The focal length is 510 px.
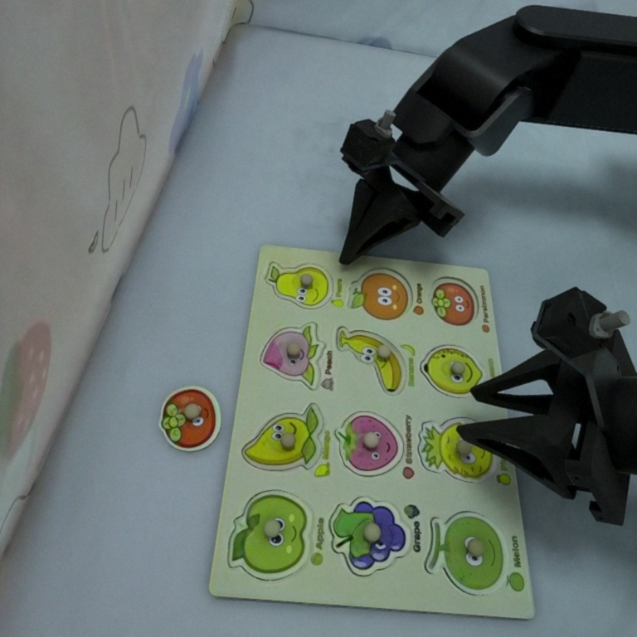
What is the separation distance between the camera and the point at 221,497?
371mm

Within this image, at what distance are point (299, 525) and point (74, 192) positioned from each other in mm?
260

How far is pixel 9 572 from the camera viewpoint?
335 mm

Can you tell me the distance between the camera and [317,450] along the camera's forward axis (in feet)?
1.274

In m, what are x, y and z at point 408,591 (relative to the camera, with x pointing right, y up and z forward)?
(0.061, -0.187, 0.345)

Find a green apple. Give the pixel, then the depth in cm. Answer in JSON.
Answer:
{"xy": [255, 537], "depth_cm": 35.3}

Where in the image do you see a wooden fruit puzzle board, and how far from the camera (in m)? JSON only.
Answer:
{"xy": [407, 321], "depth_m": 0.457}

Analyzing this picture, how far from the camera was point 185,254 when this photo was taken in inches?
18.88

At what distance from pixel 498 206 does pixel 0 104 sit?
487mm

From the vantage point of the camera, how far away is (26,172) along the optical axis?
209 millimetres

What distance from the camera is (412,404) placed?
0.416 m

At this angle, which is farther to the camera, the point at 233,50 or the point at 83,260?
the point at 233,50

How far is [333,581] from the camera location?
0.344 meters

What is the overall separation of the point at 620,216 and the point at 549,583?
0.401 m

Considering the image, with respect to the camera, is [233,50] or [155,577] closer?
[155,577]

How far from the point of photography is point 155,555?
348mm

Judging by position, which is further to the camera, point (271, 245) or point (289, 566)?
point (271, 245)

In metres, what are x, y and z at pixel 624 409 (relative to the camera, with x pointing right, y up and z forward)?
(0.170, -0.050, 0.280)

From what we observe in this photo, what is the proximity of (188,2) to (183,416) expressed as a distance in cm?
31.0
